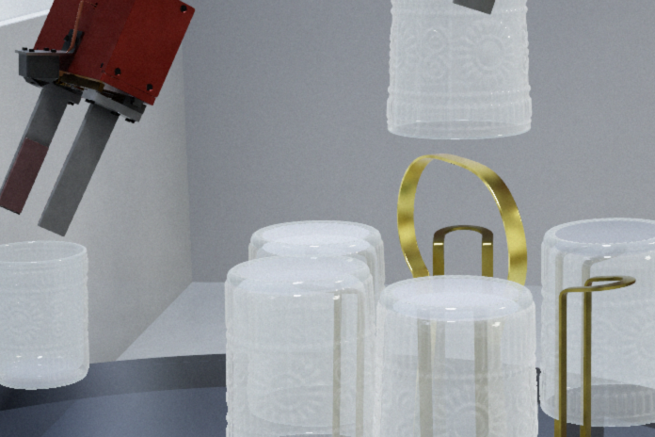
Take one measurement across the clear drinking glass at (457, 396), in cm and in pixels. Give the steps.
Real size ~ 7.4 cm
Opposite edges: (374, 396), (537, 396)
Size in pixels = 537 - 374 = 163 px
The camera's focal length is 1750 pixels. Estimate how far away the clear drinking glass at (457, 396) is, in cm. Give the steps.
Distance from the camera = focal length * real size / size in pixels = 1750 * 7.4 / 163 = 79.4 cm
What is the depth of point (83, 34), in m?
1.245
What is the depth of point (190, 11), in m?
1.207
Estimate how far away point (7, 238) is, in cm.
243.5
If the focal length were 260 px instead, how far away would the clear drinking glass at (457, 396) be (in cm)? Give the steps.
Distance from the camera = focal length * real size / size in pixels = 260 * 7.4 / 163 = 11.8 cm
